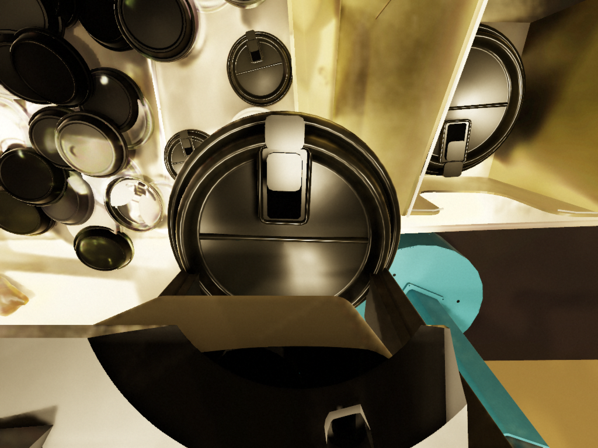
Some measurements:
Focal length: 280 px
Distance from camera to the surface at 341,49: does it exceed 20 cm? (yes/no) Yes
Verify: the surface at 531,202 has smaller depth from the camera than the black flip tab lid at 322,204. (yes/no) No
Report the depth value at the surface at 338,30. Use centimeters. 35 cm
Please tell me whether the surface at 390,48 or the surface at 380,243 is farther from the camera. The surface at 390,48
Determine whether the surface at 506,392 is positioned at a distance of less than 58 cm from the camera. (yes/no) No
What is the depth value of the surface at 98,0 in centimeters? 34 cm
